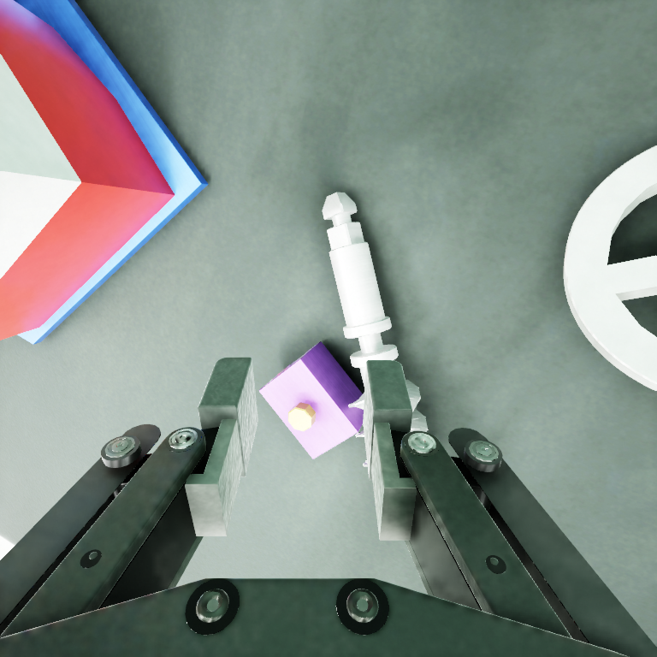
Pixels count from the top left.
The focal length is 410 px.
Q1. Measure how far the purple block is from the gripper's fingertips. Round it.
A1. 0.05 metres

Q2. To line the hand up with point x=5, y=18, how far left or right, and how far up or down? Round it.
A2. left by 0.10 metres, up by 0.08 metres

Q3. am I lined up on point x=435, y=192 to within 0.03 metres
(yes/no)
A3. no

